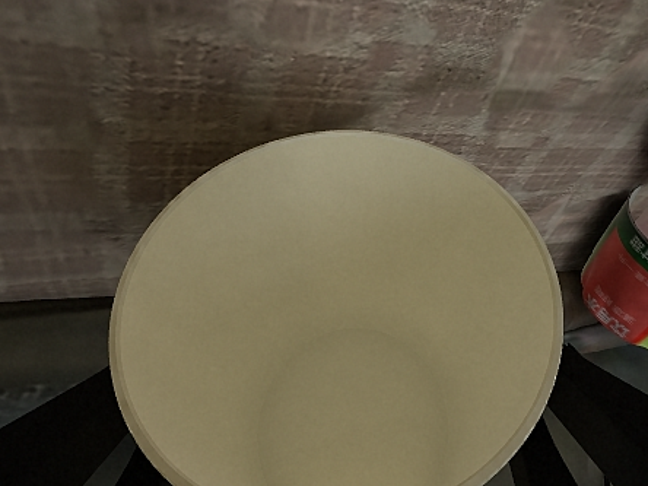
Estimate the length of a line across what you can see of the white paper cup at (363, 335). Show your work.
Real size ≈ 7.2 cm
Edges: (109, 335), (563, 335)
Size in pixels = 563 - 109 = 454 px
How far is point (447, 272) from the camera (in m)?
0.116
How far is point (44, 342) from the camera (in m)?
0.173
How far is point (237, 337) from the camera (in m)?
0.118
